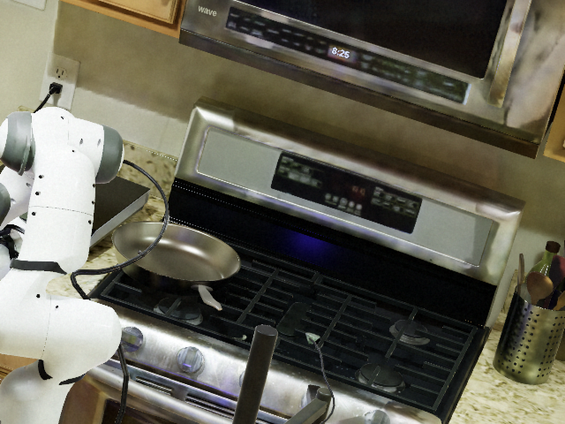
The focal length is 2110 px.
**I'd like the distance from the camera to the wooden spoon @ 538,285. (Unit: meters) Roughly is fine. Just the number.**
4.2

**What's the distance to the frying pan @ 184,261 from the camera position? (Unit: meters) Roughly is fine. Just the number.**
4.4

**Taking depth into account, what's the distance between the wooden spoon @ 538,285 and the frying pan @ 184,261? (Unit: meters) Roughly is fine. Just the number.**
0.7

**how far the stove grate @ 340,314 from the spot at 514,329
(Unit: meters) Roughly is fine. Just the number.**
0.4

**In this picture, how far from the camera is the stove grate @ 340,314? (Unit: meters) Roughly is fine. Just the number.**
4.4

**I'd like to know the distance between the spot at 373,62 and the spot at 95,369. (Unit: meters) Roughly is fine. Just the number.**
0.8

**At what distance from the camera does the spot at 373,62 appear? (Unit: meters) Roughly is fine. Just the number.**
4.1

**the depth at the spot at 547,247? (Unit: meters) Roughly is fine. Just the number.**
4.5

